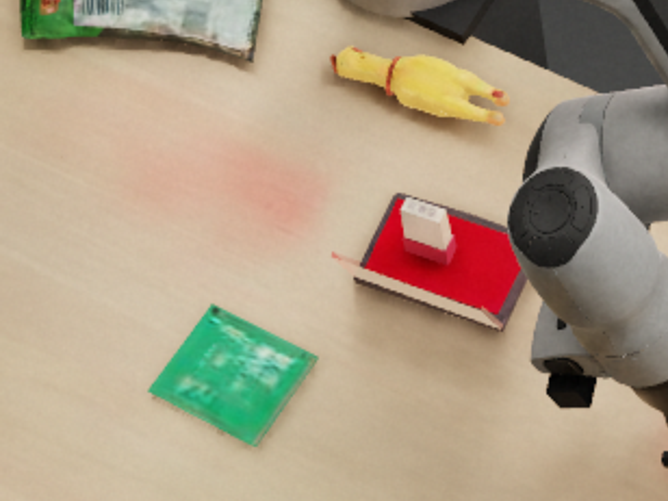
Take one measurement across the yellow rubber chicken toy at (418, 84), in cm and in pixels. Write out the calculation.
Real size ≈ 4.3 cm
Endpoints: (411, 108), (427, 56)
Size in the image = sqrt((427 - 411)^2 + (108 - 56)^2) = 54 px
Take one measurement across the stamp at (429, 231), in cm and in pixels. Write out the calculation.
Real size ≈ 4.6 cm
Endpoints: (401, 222), (455, 240)
Size in the image = sqrt((455 - 401)^2 + (240 - 222)^2) = 57 px
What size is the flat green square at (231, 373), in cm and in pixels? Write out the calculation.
Real size ≈ 10.0 cm
Endpoints: (180, 346), (288, 403)
Size in the image = sqrt((288 - 180)^2 + (403 - 346)^2) = 122 px
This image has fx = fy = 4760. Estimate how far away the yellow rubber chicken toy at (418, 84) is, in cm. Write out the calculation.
Depth = focal length * real size / size in the image = 4760 * 4.3 / 54 = 379.0 cm
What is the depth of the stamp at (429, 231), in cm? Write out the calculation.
Depth = focal length * real size / size in the image = 4760 * 4.6 / 57 = 384.1 cm
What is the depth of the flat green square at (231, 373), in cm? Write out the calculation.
Depth = focal length * real size / size in the image = 4760 * 10.0 / 122 = 390.2 cm
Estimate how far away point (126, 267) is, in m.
3.742
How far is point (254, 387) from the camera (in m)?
3.680
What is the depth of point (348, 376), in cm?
368.9
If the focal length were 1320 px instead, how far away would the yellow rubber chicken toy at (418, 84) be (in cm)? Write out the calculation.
Depth = focal length * real size / size in the image = 1320 * 4.3 / 54 = 105.1 cm
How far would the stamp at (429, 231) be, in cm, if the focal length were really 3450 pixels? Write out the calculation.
Depth = focal length * real size / size in the image = 3450 * 4.6 / 57 = 278.4 cm
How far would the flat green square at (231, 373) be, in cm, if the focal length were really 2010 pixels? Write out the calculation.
Depth = focal length * real size / size in the image = 2010 * 10.0 / 122 = 164.8 cm
